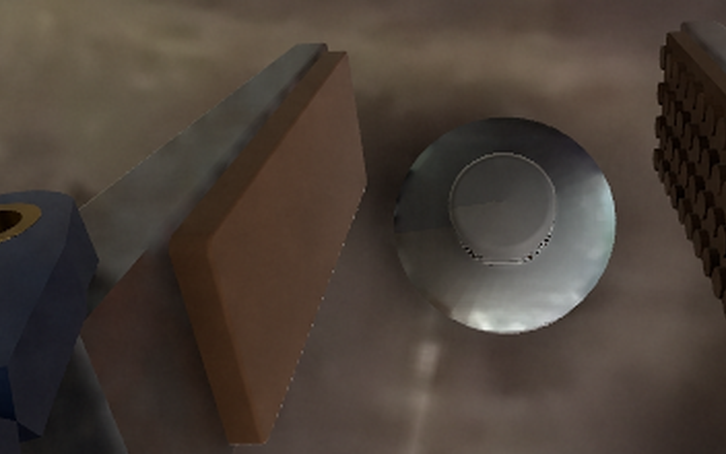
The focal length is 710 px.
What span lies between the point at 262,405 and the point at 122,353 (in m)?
0.02

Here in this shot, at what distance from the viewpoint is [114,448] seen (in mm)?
46

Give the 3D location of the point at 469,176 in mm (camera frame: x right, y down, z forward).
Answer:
(16, -7, 103)

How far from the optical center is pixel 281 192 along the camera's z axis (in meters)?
0.07

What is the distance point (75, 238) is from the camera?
0.144 feet

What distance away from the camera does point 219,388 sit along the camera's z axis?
0.191ft

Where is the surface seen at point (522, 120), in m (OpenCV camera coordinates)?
(0.026, -0.018, 0.114)

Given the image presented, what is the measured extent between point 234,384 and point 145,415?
1.0cm

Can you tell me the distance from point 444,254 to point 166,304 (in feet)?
0.21

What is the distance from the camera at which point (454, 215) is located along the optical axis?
0.10 metres

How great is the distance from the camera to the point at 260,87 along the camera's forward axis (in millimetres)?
82

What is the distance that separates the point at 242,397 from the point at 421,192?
6.2 cm

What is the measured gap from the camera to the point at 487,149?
4.48 inches

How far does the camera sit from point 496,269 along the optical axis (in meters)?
0.11

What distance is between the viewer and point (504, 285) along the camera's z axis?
107 millimetres

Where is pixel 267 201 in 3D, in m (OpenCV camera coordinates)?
(-0.008, -0.002, 0.064)
